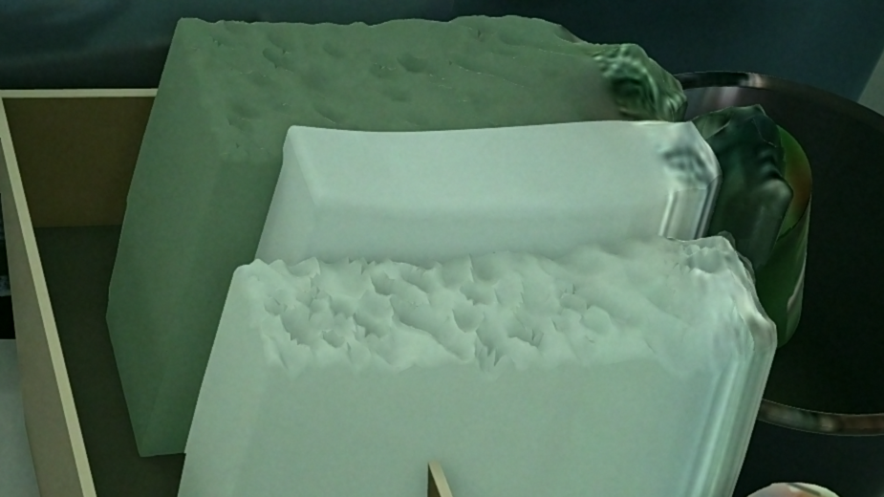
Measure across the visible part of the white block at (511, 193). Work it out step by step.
Actual span ≈ 21.6 cm
Endpoints: (272, 197), (719, 190)
Apparent span = √((719 - 272)² + (197 - 190)²) = 447 px
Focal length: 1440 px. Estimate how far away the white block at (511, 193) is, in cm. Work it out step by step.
Distance from the camera = focal length × actual span / apparent span = 1440 × 21.6 / 447 = 69.6 cm
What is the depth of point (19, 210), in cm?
71.1
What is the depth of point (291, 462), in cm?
64.7
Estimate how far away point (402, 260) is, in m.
0.673
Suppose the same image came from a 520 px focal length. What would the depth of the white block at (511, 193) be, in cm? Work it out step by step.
Distance from the camera = focal length × actual span / apparent span = 520 × 21.6 / 447 = 25.1 cm
